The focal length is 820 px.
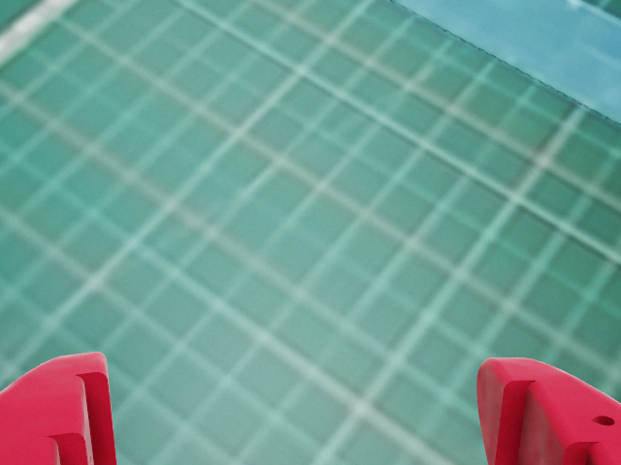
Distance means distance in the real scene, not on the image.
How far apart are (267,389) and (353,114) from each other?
0.058m

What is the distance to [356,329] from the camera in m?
0.139

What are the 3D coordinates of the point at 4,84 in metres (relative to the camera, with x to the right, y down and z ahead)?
(-0.061, -0.030, 0.163)

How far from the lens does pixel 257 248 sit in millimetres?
146

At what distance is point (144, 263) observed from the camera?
0.144 meters

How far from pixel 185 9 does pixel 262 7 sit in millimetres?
16

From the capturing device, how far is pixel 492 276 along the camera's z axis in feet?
0.474

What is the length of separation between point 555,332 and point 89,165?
0.293ft

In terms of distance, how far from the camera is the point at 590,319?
0.141 metres

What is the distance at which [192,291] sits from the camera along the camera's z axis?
0.466ft

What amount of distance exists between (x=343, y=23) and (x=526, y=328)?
0.074m

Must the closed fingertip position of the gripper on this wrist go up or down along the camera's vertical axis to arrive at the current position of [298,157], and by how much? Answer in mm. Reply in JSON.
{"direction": "up", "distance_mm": 28}

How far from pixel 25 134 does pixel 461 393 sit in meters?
0.094

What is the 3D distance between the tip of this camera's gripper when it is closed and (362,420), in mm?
53

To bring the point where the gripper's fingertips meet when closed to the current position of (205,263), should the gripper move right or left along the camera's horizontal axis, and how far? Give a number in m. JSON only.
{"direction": "left", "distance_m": 0.019}

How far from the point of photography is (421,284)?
0.143m

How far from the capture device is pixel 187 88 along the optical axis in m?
0.163

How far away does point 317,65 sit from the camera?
0.167m

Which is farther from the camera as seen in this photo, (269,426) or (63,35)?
(63,35)

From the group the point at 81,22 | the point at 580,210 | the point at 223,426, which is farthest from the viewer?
the point at 81,22

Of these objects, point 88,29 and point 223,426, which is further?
point 88,29

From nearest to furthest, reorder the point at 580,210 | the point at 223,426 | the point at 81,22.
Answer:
the point at 223,426 < the point at 580,210 < the point at 81,22

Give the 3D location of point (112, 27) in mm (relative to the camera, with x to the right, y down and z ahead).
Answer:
(-41, -43, 171)

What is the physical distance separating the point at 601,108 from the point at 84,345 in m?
0.107

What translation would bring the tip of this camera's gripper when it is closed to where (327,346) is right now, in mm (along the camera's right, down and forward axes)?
(2, 5, 56)

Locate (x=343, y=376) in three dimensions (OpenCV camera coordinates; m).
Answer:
(0.005, 0.024, 0.135)

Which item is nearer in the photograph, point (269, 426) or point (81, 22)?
point (269, 426)
